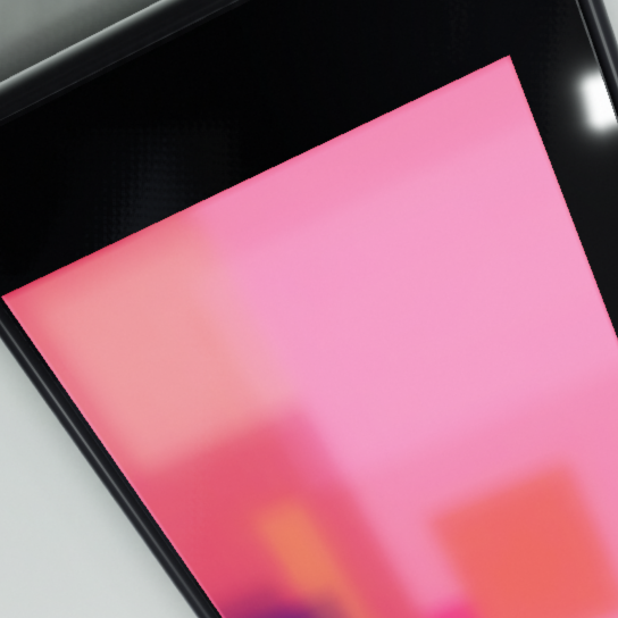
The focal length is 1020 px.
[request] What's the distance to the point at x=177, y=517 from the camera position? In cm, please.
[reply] about 13.8 cm
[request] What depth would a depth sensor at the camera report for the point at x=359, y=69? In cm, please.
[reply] about 11.4 cm
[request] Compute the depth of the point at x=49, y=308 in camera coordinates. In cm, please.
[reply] about 12.5 cm
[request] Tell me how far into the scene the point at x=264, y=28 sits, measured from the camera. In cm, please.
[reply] about 11.2 cm
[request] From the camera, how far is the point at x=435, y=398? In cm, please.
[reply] about 13.2 cm
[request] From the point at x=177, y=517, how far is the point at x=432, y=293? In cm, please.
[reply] about 4.7 cm
